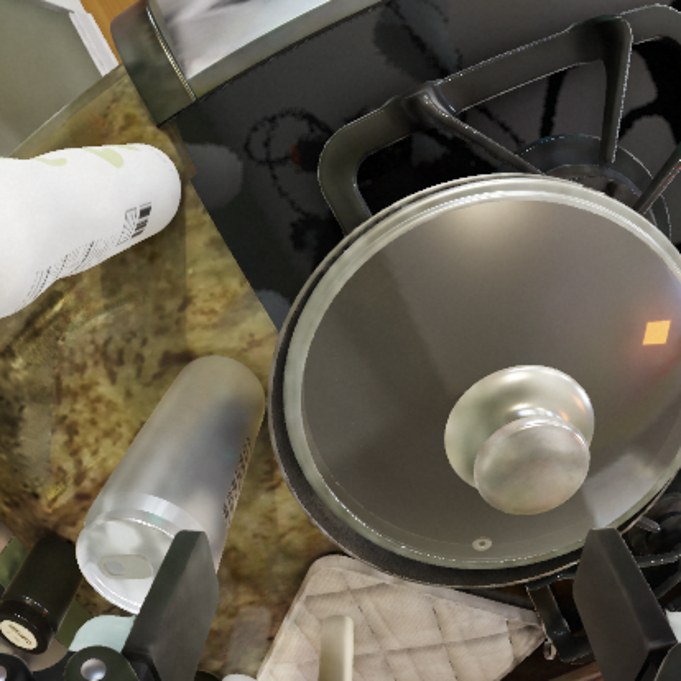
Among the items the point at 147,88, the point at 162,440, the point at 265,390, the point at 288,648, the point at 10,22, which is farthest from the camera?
the point at 10,22

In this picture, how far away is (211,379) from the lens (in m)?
0.281

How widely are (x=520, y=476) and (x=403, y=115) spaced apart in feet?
0.554

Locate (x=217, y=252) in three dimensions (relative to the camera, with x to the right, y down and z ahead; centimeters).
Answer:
(-6.8, -5.0, 29.6)

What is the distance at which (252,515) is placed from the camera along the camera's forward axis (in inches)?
14.15

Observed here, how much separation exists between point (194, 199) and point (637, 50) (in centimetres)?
26.2

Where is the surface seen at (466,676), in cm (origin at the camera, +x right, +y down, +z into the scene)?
(10.9, 29.4, 40.3)

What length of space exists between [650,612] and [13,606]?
1.281ft

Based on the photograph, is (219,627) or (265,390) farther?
(219,627)

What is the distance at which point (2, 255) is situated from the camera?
0.441ft

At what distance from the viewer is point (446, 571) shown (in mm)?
259

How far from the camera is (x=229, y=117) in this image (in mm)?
270

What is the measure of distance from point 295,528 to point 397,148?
256mm

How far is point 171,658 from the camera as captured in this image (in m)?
0.086

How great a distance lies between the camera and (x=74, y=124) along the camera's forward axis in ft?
0.887

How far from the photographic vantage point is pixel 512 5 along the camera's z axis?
0.242 metres

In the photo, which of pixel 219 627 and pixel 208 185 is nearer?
pixel 208 185
